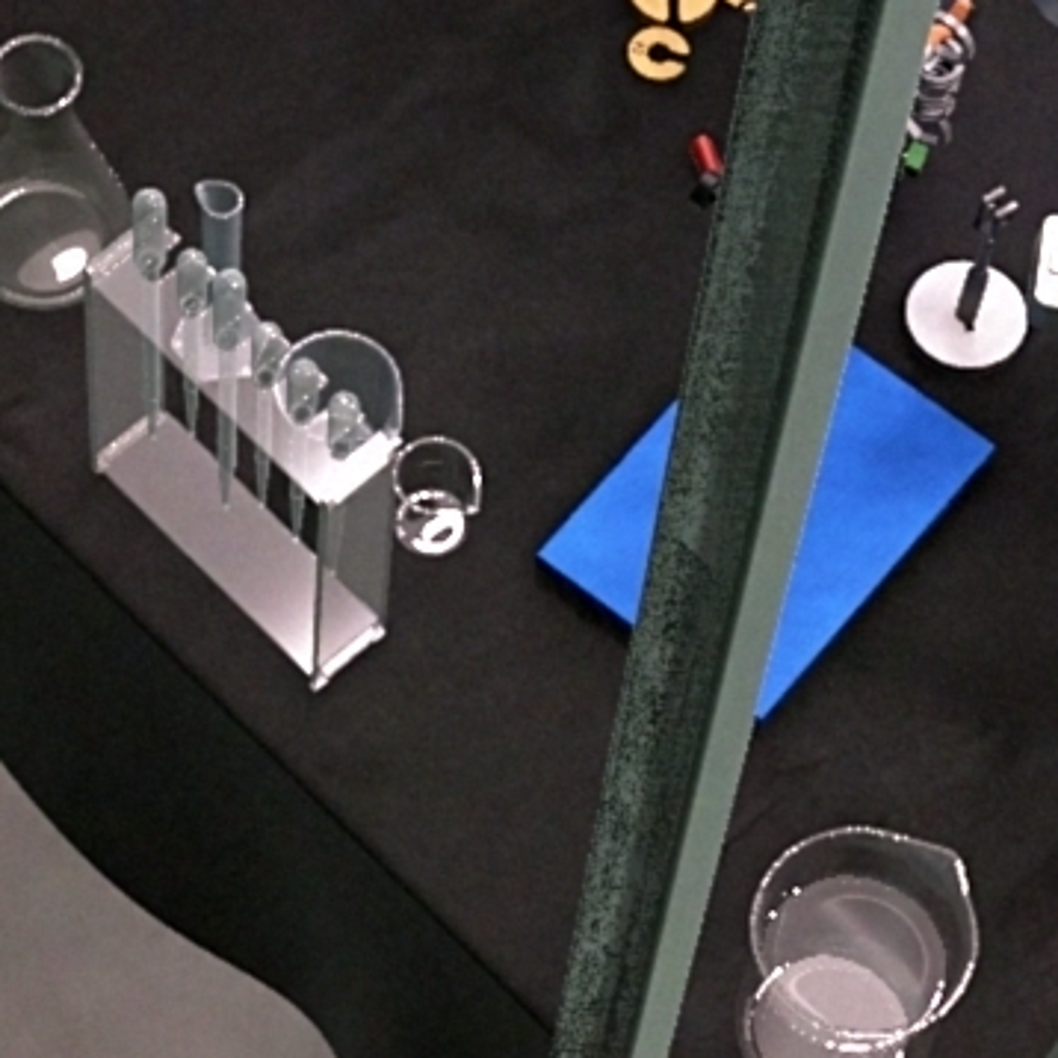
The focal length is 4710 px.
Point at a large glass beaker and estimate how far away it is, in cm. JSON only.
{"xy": [861, 1024], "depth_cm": 195.3}
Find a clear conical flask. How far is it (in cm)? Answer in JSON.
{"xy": [33, 211], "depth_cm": 211.8}
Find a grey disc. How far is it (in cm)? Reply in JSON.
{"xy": [964, 350], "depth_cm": 218.0}
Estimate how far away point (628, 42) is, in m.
2.259
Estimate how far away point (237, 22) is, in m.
2.254
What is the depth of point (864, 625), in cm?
212.6
